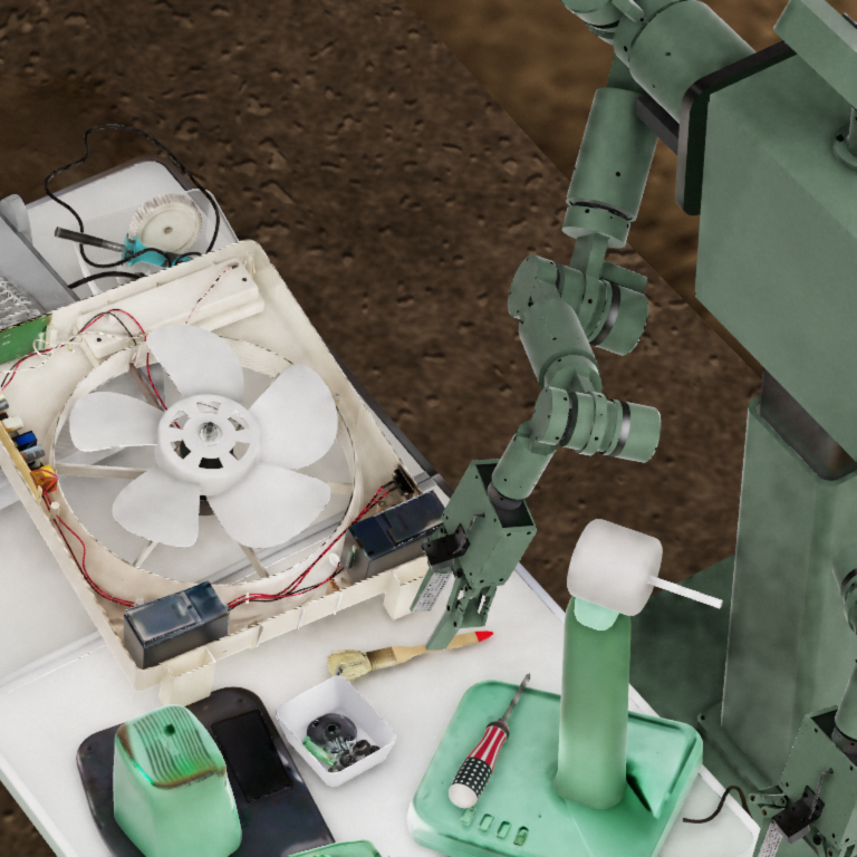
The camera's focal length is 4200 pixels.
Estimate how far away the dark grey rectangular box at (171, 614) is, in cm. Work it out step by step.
Physical span ≈ 6.2 cm
Opposite edges: (164, 595), (186, 651)
Apparent span = sqrt((186 - 164)^2 + (651 - 595)^2) = 60 px
Depth = focal length * physical span / apparent span = 4200 * 6.2 / 60 = 434.0 cm
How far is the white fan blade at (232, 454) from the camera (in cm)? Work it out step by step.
Physical span ≈ 28.5 cm
Opposite edges: (79, 399), (331, 490)
Apparent span = sqrt((331 - 79)^2 + (490 - 399)^2) = 268 px
Depth = focal length * physical span / apparent span = 4200 * 28.5 / 268 = 446.6 cm
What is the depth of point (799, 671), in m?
4.542
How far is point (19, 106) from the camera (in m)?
5.966
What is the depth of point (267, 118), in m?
5.946
